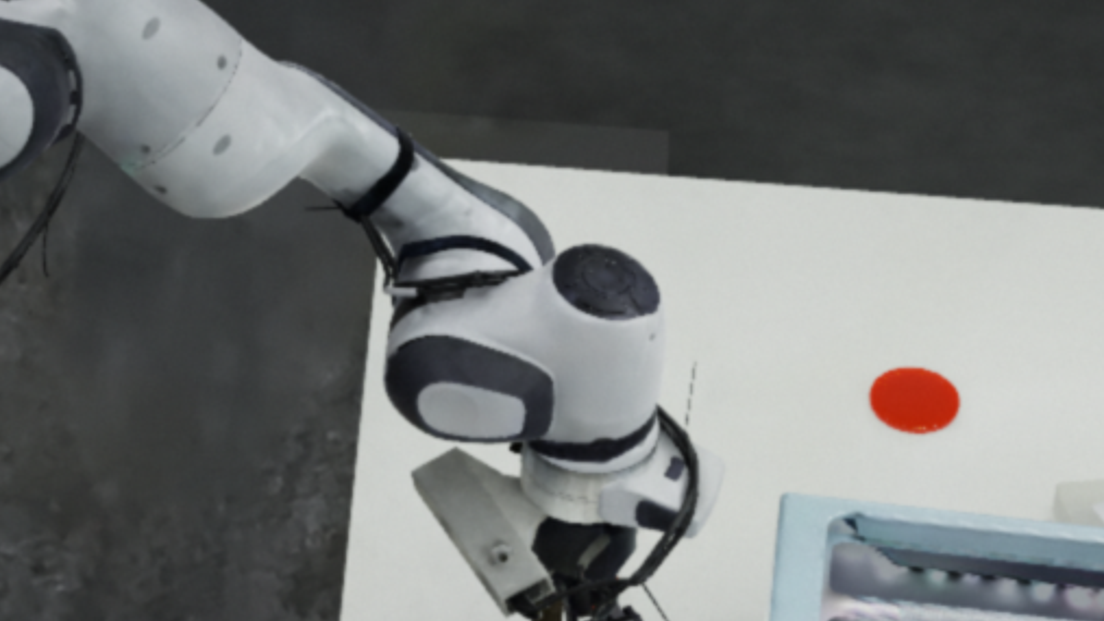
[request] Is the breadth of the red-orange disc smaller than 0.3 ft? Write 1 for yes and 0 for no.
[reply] 1
